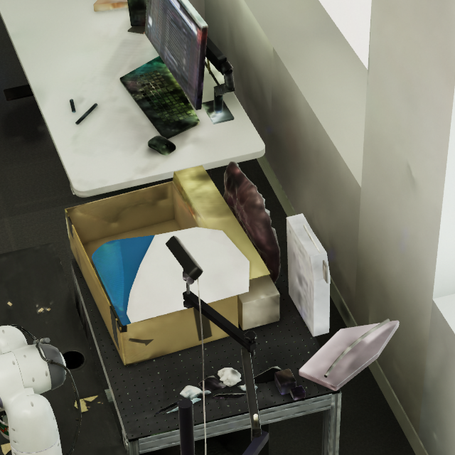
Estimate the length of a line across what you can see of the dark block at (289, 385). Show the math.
True size ≈ 9.2 cm
Endpoints: (281, 370), (296, 399)
Apparent size = sqrt((296 - 281)^2 + (399 - 370)^2) = 33 px
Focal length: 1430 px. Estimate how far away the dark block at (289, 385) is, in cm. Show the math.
Depth = focal length * true size / apparent size = 1430 * 9.2 / 33 = 398.7 cm
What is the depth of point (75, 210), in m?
4.323
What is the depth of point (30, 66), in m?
5.324
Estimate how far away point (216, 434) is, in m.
3.911
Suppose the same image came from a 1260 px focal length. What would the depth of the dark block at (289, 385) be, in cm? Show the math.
Depth = focal length * true size / apparent size = 1260 * 9.2 / 33 = 351.3 cm
